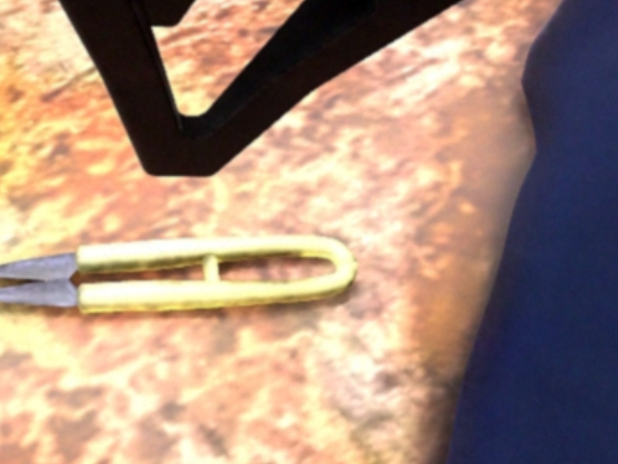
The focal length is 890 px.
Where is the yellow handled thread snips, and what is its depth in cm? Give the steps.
Location: (234, 247)
Edge pixels: (44, 280), (357, 265)
Size in the image = √((357 - 44)² + (280 - 265)²) = 313 px
Actual size ≈ 8.7 cm
Distance = focal length × actual size / size in the image = 890 × 8.7 / 313 = 24.7 cm
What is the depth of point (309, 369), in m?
0.235
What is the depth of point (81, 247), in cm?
24.6
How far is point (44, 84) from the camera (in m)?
0.290
